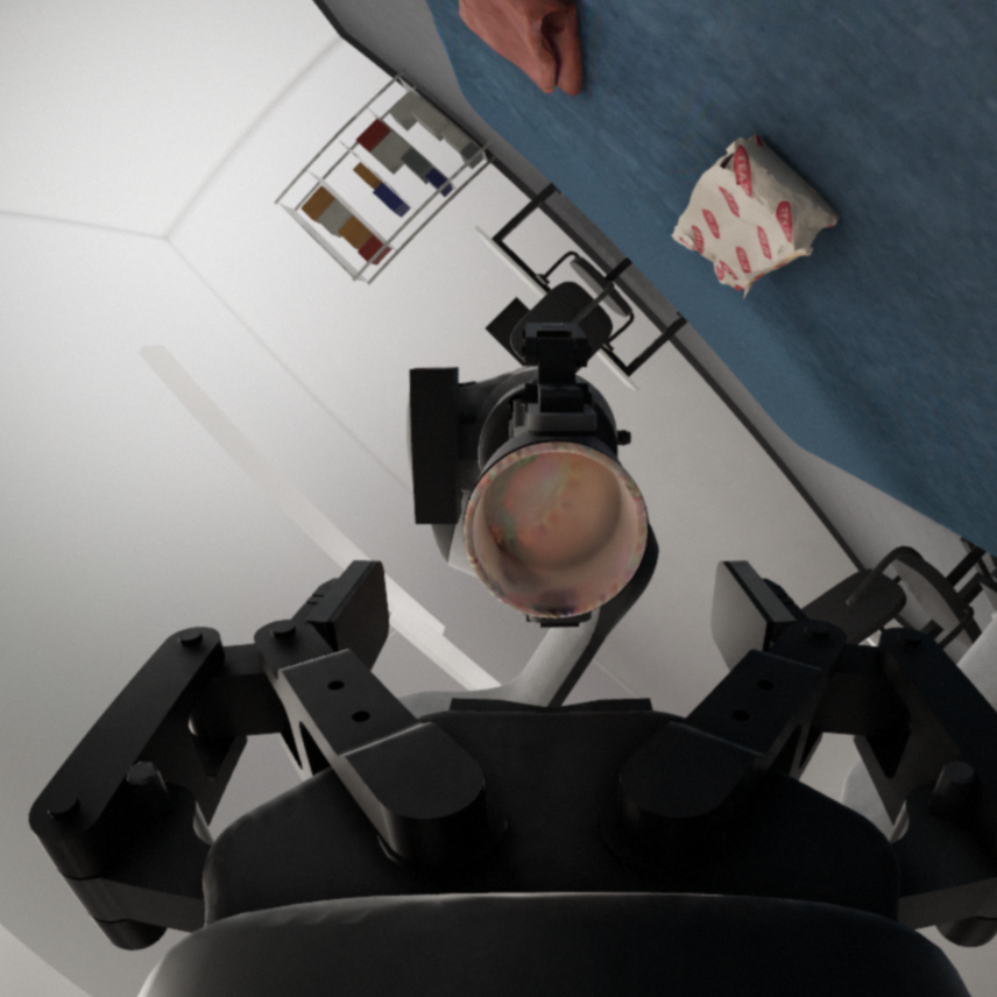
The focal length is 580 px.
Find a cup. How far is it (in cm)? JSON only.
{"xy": [524, 542], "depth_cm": 21.7}
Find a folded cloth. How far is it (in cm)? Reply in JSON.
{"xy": [513, 30], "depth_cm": 31.0}
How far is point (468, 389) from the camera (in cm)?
34.4
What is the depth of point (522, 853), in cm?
5.6
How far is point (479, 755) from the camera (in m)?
0.072
